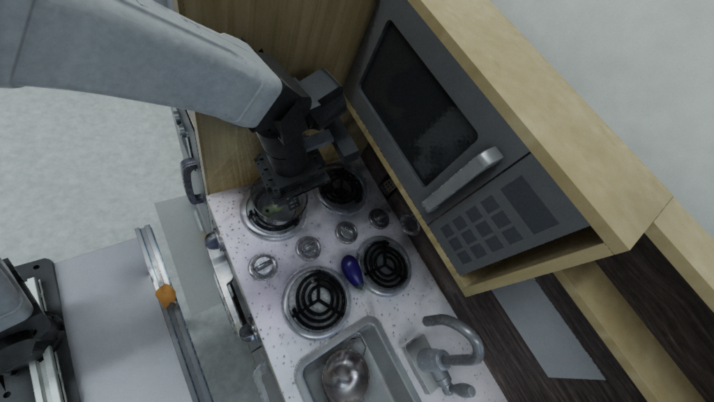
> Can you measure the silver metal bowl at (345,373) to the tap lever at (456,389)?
around 20.6 cm
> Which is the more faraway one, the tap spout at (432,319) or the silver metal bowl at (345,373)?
the silver metal bowl
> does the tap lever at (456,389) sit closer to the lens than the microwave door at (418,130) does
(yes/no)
no
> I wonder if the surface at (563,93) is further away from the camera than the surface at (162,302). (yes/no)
no
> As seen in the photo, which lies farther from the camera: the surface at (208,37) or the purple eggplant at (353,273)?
the purple eggplant at (353,273)
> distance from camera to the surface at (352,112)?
around 47.0 cm
